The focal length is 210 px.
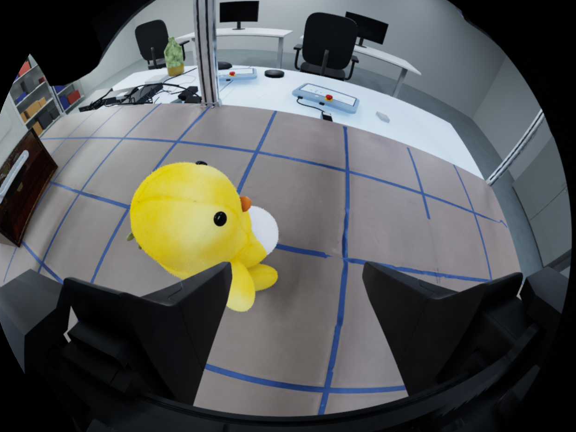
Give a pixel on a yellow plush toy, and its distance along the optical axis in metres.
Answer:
[171,209], 0.147 metres

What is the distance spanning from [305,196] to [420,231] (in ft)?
0.964

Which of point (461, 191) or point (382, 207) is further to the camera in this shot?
point (461, 191)

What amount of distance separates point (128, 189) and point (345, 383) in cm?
61.8

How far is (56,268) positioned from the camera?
26.9 cm

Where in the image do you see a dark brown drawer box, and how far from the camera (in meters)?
(53, 166), 0.410 meters

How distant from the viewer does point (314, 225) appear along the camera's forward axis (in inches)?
16.33

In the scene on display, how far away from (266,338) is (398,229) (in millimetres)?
360

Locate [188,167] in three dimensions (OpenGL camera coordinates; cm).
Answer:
(-8.8, 4.3, -16.9)

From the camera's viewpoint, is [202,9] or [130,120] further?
[130,120]

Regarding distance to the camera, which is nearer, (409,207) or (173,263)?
(173,263)

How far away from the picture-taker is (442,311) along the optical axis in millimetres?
49

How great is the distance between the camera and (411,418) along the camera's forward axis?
0.018 metres

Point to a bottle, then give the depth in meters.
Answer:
(174, 70), 0.994 meters

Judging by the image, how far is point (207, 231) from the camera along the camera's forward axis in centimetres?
16.2

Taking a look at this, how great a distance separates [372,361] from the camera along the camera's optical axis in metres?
0.277

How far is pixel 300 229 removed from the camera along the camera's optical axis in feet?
1.335

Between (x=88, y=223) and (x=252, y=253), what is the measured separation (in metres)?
0.451

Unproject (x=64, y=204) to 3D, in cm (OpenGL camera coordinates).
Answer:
(-65.6, 3.6, -36.1)

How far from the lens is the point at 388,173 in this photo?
53.4 centimetres
